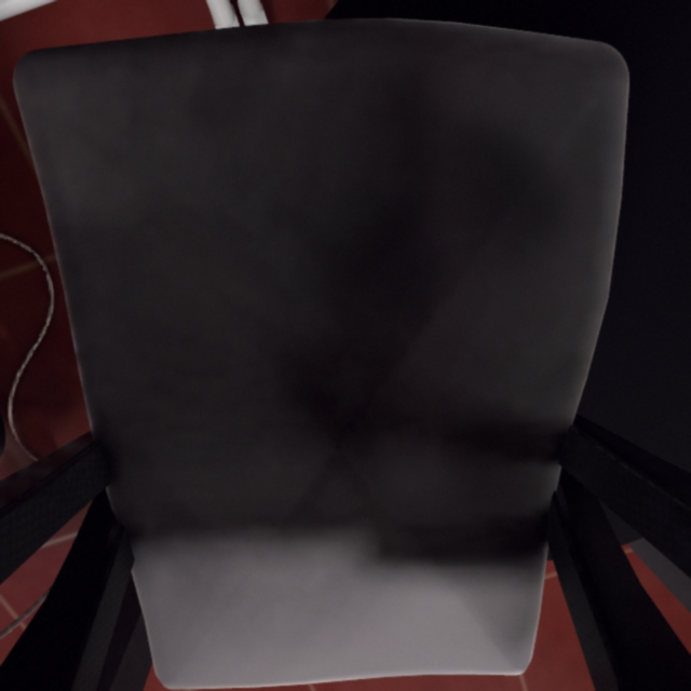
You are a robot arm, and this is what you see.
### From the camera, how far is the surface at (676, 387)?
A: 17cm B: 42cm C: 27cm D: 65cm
A

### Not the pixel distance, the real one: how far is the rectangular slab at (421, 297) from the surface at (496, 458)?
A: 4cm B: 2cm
A

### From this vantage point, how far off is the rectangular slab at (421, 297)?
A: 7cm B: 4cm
A

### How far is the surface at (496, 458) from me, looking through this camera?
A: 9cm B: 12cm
A

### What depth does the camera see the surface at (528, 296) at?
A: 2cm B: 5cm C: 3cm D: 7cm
D

